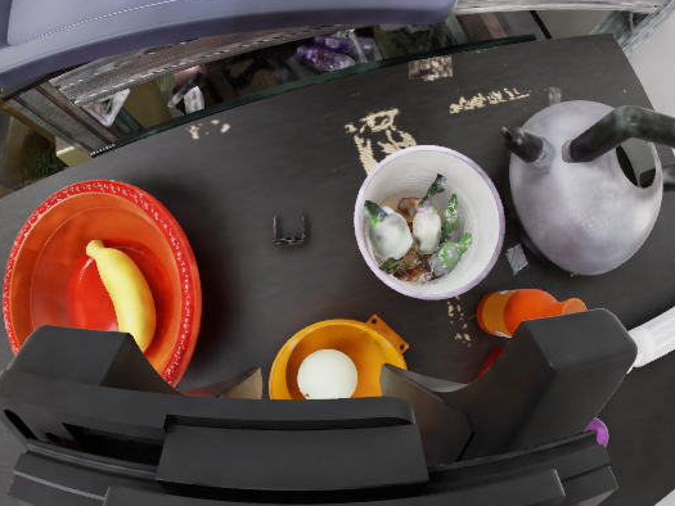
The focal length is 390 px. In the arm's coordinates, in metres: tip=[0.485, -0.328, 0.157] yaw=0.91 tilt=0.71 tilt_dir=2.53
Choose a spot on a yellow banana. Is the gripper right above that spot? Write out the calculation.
Yellow banana: pixel (130, 299)
Spot straight below the gripper: (324, 343)
Gap right in the picture ≈ -0.134 m
Gap up in the picture ≈ 0.031 m
Picture right, in the arm's axes = (cos(yaw), sin(yaw)) = (cos(0.91), sin(0.91)) = (0.614, 0.790)
Picture up, in the arm's axes = (-sin(yaw), cos(yaw)) = (-0.790, 0.614)
Move = gap right × picture right + gap up × picture up = -0.134 × (0.614, 0.790) + 0.031 × (-0.790, 0.614) = (-0.107, -0.087) m
Target = tip + move = (0.485, -0.328) + (-0.107, -0.087) = (0.378, -0.415) m
Distance to move = √((-0.107)² + (-0.087)²) = 0.138 m
Lined up (within 0.02 m)? 0.138 ≥ 0.02, so no
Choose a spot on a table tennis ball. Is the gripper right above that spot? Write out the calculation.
Table tennis ball: pixel (328, 378)
Spot straight below the gripper: (324, 343)
Gap right in the picture ≈ 0.003 m
Gap up in the picture ≈ -0.017 m
Picture right, in the arm's axes = (cos(yaw), sin(yaw)) = (cos(0.91), sin(0.91)) = (0.614, 0.790)
Picture up, in the arm's axes = (-sin(yaw), cos(yaw)) = (-0.790, 0.614)
Move = gap right × picture right + gap up × picture up = 0.003 × (0.614, 0.790) + (-0.017) × (-0.790, 0.614) = (0.015, -0.008) m
Target = tip + move = (0.485, -0.328) + (0.015, -0.008) = (0.500, -0.336) m
Distance to move = √(0.015² + (-0.008)²) = 0.017 m
Lined up (within 0.02 m)? 0.017 < 0.02, so yes
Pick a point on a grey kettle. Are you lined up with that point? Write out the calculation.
Grey kettle: pixel (566, 208)
Spot straight below the gripper: (324, 343)
Gap right in the picture ≈ 0.164 m
Gap up in the picture ≈ 0.081 m
Picture right, in the arm's axes = (cos(yaw), sin(yaw)) = (cos(0.91), sin(0.91)) = (0.614, 0.790)
Picture up, in the arm's axes = (-sin(yaw), cos(yaw)) = (-0.790, 0.614)
Move = gap right × picture right + gap up × picture up = 0.164 × (0.614, 0.790) + 0.081 × (-0.790, 0.614) = (0.037, 0.179) m
Target = tip + move = (0.485, -0.328) + (0.037, 0.179) = (0.522, -0.149) m
Distance to move = √(0.037² + 0.179²) = 0.183 m
Lined up (within 0.02 m)? 0.183 ≥ 0.02, so no
